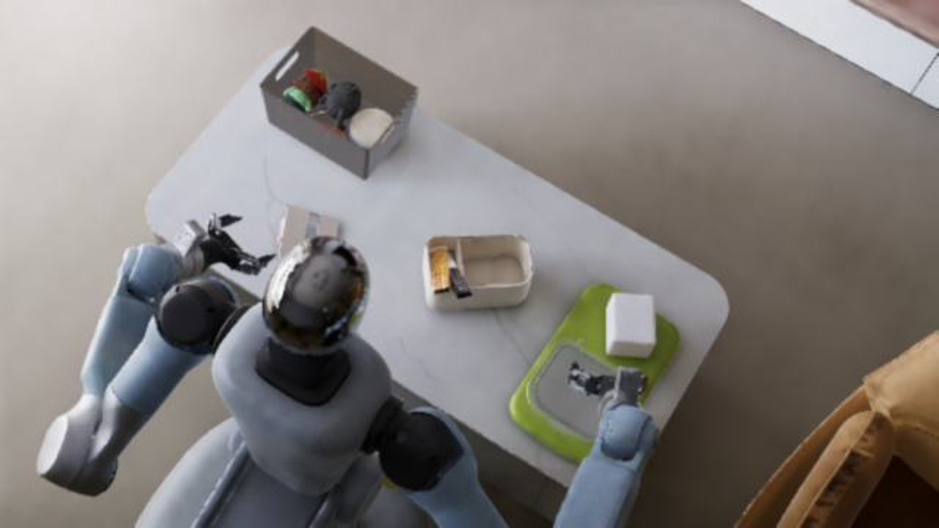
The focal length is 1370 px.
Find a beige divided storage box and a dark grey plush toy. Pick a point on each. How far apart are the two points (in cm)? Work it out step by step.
Beige divided storage box: pixel (493, 283), depth ≈ 279.2 cm
Dark grey plush toy: pixel (345, 94), depth ≈ 298.7 cm
Offset across the image ≈ 51.9 cm
Depth offset = 298.7 − 279.2 = 19.5 cm
Distance = √(offset across the image² + depth offset²) = √(51.9² + 19.5²) = 55.4 cm
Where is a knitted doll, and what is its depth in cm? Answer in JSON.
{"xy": [317, 81], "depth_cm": 299.8}
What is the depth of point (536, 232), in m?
2.956
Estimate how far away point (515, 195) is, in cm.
299.2
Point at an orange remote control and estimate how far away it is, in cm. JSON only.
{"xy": [443, 273], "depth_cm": 276.8}
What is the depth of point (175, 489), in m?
2.744
